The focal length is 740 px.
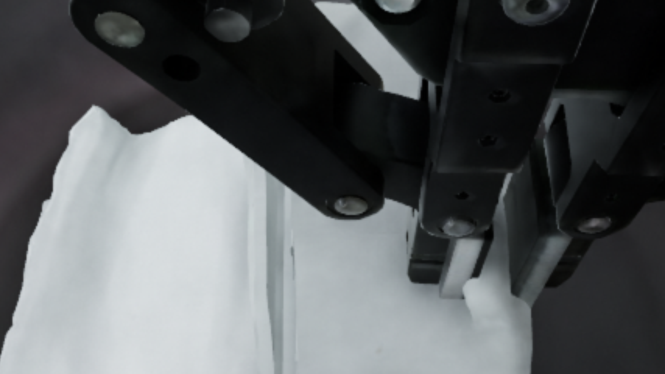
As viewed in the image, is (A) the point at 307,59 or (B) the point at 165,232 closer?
(A) the point at 307,59

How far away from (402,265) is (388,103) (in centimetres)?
4.8

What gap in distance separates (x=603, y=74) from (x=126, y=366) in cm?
16.3

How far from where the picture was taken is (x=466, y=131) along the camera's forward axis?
9.5cm

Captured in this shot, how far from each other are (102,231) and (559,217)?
158 mm

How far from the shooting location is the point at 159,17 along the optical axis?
0.086 metres

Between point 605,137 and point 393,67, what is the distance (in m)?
0.083

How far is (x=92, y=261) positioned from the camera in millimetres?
230

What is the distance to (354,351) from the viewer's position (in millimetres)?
147

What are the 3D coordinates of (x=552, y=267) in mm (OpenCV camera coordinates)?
(43, 16, 141)

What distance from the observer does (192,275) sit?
0.220 meters

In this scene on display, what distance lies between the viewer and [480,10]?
2.93 inches

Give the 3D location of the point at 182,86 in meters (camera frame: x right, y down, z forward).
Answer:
(-0.019, -0.013, 0.096)

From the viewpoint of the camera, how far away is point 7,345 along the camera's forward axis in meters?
0.206

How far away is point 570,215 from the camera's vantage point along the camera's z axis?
12.2 cm

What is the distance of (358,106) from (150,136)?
0.156m

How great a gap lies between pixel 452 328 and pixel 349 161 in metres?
0.055

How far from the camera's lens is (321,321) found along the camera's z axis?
15.1cm

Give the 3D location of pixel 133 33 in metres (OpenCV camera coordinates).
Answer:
(-0.023, -0.018, 0.087)
